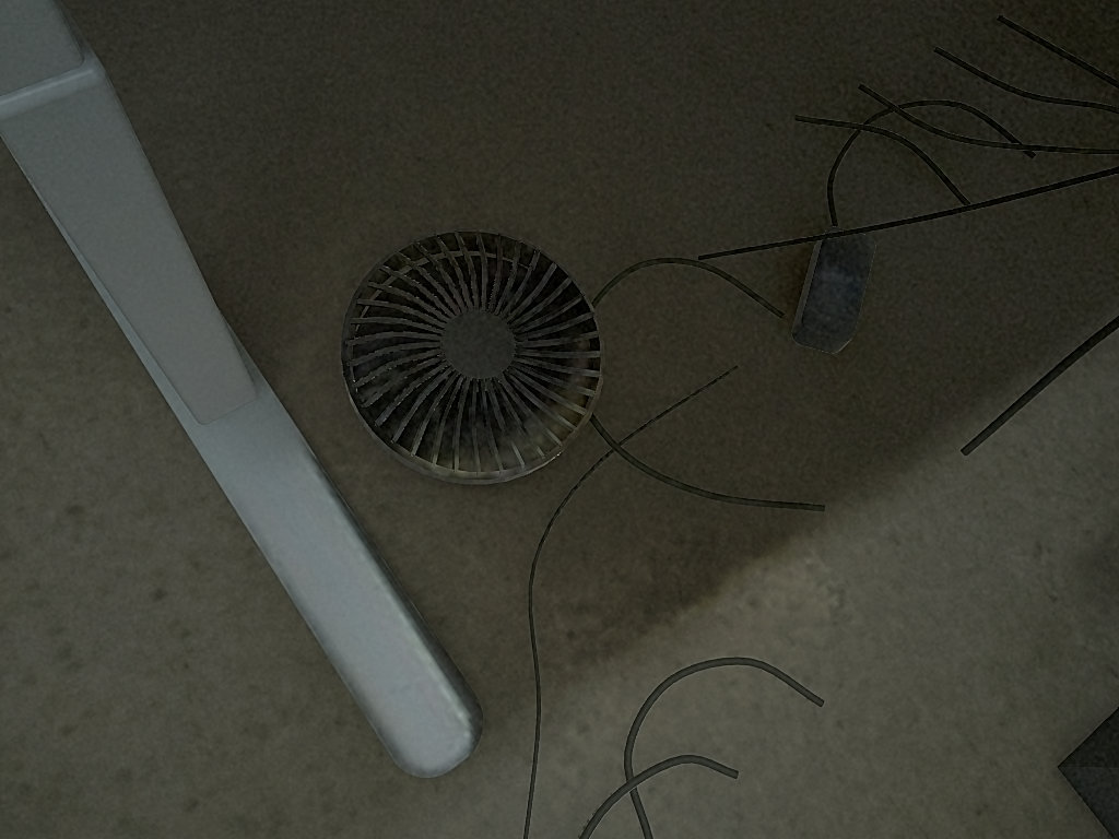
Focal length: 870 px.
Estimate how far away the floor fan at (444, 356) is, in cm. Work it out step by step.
Real size ≈ 20.7 cm
Edge pixels: (340, 356), (605, 356)
Size in pixels = 605 - 340 = 265 px
Depth = focal length · real size / size in pixels = 870 · 20.7 / 265 = 68.0 cm
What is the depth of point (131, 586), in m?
0.657
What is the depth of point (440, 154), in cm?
83.7
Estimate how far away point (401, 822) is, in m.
0.624
